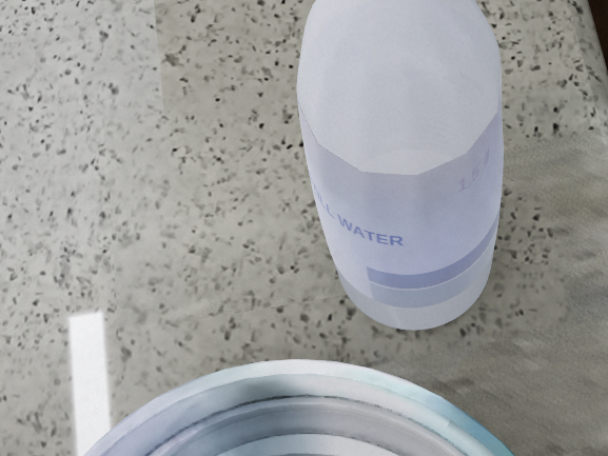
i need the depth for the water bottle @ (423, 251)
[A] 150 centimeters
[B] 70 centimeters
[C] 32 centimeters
C
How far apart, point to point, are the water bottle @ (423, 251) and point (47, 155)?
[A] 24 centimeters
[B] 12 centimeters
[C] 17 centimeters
A
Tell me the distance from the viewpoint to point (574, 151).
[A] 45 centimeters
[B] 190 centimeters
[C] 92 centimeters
A
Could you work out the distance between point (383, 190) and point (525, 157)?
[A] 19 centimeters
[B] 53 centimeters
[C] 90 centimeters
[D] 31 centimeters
A
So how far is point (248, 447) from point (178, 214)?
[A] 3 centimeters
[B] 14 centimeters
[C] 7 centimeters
B
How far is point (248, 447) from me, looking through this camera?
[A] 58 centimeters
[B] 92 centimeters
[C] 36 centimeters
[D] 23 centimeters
C
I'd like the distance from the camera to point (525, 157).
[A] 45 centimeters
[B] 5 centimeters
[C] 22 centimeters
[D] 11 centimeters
A
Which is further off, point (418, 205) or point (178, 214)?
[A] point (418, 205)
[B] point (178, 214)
B
